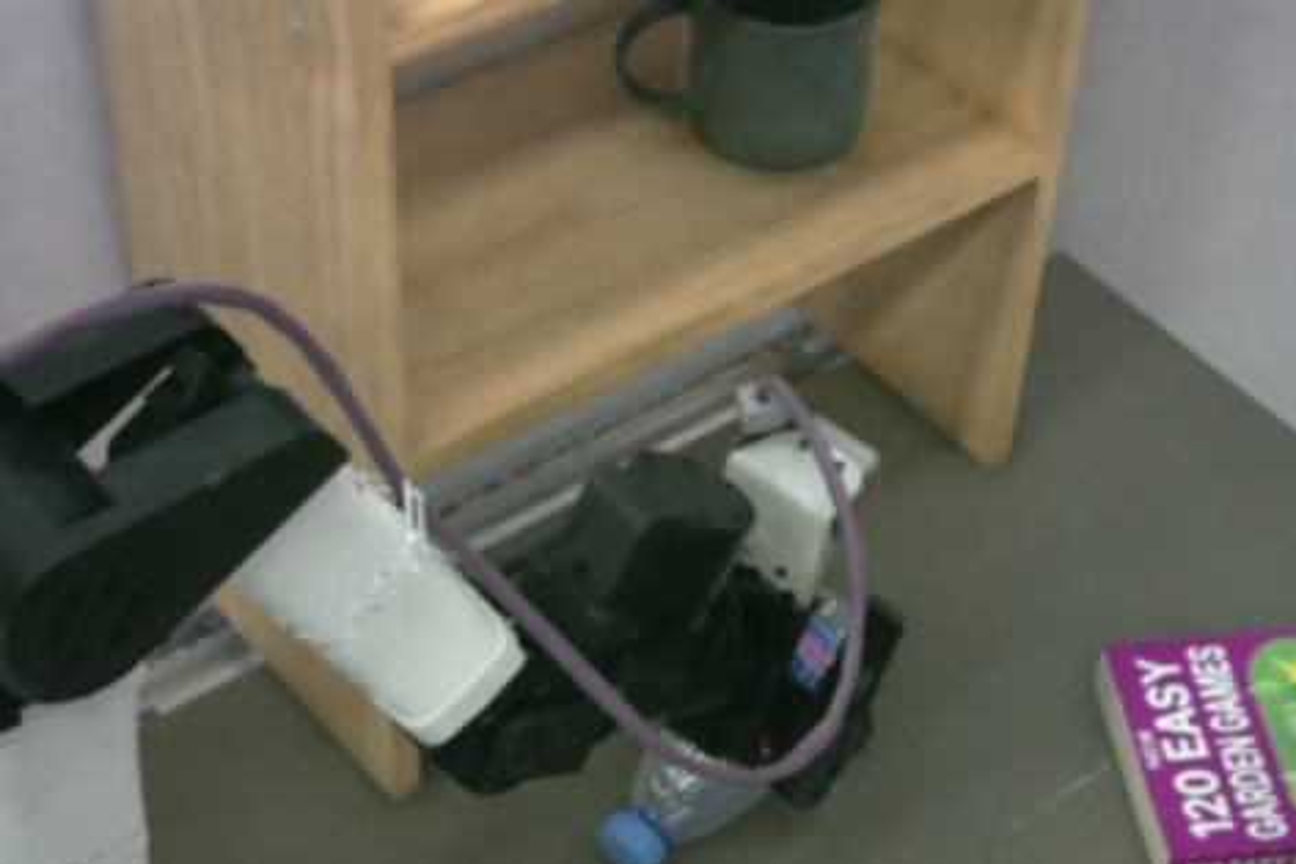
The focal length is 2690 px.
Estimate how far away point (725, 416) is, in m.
1.522
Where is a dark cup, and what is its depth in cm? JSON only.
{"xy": [796, 72], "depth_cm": 123.7}
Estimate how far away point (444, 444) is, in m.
1.134
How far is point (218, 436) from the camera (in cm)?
83.0
